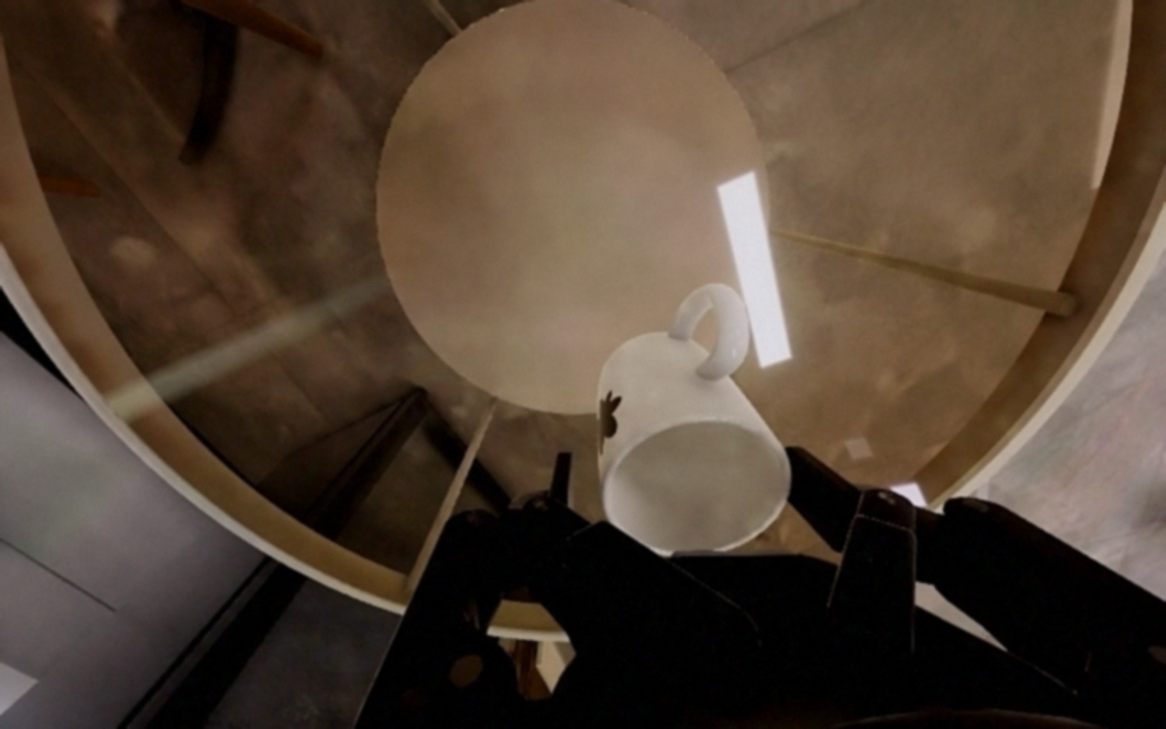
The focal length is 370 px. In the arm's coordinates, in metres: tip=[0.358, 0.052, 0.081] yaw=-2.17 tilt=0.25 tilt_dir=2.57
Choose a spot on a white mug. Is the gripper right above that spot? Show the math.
White mug: pixel (662, 479)
Spot straight below the gripper: (649, 390)
Gap right in the picture: about 0.001 m
Gap up in the picture: about -0.027 m
Picture right, in the arm's axes = (cos(yaw), sin(yaw)) = (cos(-2.17), sin(-2.17)) = (-0.564, -0.826)
Picture up, in the arm's axes = (-sin(yaw), cos(yaw)) = (0.826, -0.564)
Move = gap right * picture right + gap up * picture up = 0.001 * (-0.564, -0.826) + (-0.027) * (0.826, -0.564) = (-0.023, 0.014) m
Goal = tip + move = (0.358, 0.052) + (-0.023, 0.014) = (0.335, 0.066) m
Length of the move = sqrt((-0.023)^2 + 0.014^2) = 0.027 m
Lined up (within 0.02 m)? 0.027 >= 0.02, so no
